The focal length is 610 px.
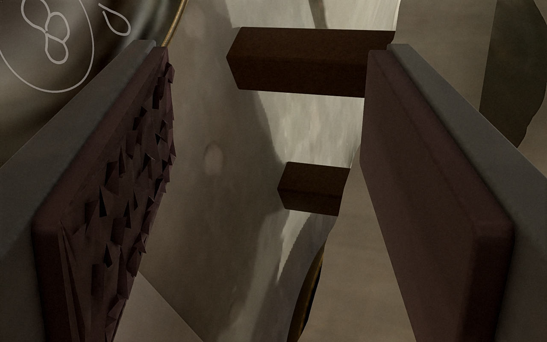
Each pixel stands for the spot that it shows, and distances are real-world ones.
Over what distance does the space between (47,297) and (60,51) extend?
0.254 metres

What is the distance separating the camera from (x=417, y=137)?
62 millimetres

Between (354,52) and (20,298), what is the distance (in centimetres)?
45.1

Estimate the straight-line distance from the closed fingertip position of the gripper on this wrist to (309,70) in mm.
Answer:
400

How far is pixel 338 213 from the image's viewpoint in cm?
65.5

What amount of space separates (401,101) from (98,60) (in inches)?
9.86

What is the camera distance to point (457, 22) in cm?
43.2

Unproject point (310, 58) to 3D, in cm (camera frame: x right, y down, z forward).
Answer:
(3.0, -8.9, 48.3)

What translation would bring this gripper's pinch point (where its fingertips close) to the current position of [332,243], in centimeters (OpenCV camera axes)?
(3.3, 5.0, 24.3)

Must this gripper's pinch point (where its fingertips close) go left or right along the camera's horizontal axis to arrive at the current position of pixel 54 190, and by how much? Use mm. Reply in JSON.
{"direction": "left", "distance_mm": 17}

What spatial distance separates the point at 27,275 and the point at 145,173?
3.0 cm

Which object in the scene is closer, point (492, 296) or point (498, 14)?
point (492, 296)

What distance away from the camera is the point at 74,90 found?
0.923 feet

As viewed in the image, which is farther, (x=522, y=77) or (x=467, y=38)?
(x=467, y=38)

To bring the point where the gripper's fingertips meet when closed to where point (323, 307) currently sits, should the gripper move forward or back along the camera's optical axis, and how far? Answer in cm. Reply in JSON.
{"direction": "forward", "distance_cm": 22.9}

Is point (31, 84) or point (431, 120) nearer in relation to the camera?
point (431, 120)

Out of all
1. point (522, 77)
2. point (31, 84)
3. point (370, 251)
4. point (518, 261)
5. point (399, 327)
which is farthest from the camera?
point (522, 77)

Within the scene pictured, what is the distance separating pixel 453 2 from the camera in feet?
1.440

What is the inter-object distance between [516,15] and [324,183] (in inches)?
11.21

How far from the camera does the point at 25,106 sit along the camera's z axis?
258mm

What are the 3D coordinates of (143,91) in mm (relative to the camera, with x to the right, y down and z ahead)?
(-16, -10, 75)

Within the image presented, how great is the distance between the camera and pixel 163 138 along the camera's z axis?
0.284 ft

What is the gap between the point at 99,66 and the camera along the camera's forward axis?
0.970 feet

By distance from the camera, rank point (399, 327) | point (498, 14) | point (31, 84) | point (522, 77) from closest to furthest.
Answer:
point (31, 84), point (399, 327), point (522, 77), point (498, 14)

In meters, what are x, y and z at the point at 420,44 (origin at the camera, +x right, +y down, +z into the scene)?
(0.102, -0.088, 0.426)

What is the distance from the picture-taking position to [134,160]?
7.0cm
